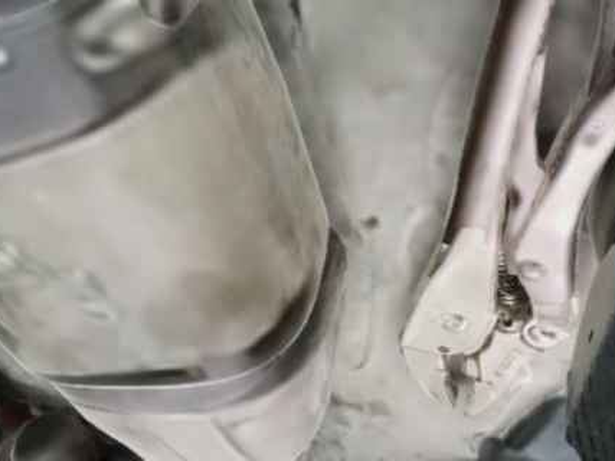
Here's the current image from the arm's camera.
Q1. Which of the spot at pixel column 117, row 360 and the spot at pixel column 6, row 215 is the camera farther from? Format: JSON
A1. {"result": "spot at pixel column 117, row 360"}

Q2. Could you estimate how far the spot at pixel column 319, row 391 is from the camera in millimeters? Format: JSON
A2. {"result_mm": 156}

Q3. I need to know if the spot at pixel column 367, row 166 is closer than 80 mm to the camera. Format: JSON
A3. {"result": false}

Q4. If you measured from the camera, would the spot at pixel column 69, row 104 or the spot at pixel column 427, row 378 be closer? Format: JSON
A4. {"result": "spot at pixel column 69, row 104"}

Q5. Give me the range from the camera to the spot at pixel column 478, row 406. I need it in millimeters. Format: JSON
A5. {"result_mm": 197}

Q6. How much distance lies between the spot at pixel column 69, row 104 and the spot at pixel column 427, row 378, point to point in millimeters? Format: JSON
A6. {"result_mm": 148}

